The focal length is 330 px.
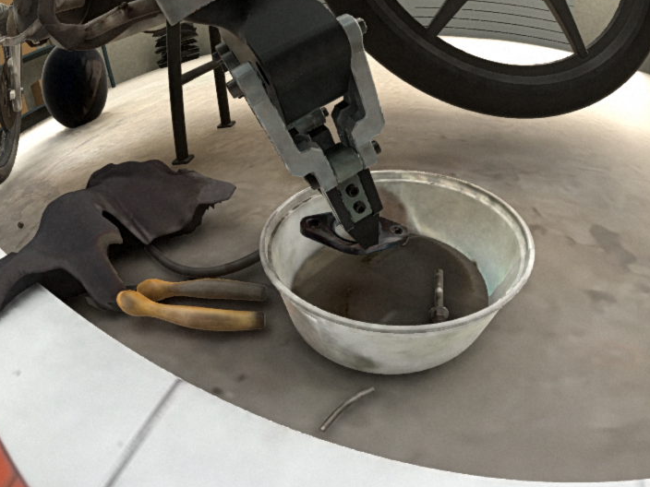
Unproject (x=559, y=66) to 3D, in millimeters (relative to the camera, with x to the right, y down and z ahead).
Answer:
(322, -241, 322)

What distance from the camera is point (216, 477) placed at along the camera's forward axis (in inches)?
3.83

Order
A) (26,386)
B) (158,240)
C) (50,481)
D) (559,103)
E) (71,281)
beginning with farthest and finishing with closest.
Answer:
(559,103) → (158,240) → (71,281) → (26,386) → (50,481)

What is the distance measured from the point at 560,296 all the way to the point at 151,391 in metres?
0.261

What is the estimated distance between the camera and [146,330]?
20.7cm

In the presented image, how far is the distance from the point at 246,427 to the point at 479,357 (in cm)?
13.2

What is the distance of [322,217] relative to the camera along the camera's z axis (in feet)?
0.625

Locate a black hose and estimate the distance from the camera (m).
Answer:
[256, 256], 0.244 m

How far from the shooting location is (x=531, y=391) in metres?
0.143

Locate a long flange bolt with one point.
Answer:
(440, 314)

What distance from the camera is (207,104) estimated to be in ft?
2.731

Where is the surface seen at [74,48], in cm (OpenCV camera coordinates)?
(-29.3, -22.5, 25.4)

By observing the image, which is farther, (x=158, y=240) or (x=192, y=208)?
(x=158, y=240)

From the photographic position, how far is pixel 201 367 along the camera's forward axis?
18.1 centimetres

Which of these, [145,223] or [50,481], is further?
[145,223]

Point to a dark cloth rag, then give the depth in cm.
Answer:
[77, 219], 21.7 cm

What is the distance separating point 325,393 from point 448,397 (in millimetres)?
66

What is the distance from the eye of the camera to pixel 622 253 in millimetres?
210

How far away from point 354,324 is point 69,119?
4.948ft

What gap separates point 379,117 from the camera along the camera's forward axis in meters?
0.102

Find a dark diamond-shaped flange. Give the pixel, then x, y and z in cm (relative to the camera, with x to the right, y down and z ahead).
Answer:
[325,230], at (0.0, -0.7, 18.2)

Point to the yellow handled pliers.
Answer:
[137, 303]
